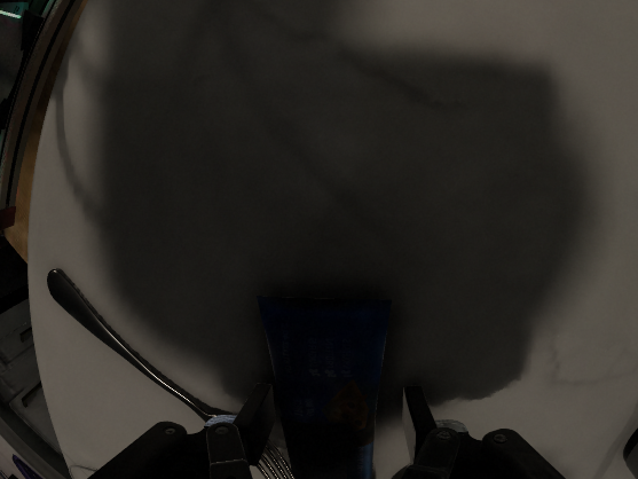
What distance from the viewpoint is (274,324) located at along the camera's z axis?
118mm

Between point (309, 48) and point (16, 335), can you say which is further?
point (16, 335)

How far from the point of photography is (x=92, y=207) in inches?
5.13

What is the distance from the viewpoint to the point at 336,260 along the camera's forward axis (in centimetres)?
12.0

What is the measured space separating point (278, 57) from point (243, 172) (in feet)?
0.146

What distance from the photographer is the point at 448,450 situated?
78 millimetres

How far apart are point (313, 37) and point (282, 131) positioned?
0.037 m

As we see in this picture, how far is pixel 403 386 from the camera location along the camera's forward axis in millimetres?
133

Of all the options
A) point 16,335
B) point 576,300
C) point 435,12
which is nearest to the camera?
point 435,12

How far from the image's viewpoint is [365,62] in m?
0.100

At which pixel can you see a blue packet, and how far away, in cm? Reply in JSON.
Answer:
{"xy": [317, 348], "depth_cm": 11.6}

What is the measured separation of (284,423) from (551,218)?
149 millimetres

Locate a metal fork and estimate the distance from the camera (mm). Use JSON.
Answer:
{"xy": [80, 314], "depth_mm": 145}

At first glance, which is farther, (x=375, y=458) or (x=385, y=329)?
(x=375, y=458)

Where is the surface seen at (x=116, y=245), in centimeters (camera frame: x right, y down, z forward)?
(-9.8, 0.3, 13.3)

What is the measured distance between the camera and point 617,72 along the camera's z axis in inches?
3.19

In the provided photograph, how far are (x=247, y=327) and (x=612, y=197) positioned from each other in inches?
6.74

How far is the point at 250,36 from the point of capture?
102 millimetres

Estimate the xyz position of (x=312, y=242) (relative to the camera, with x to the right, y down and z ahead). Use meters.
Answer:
(-0.003, 0.001, 0.120)
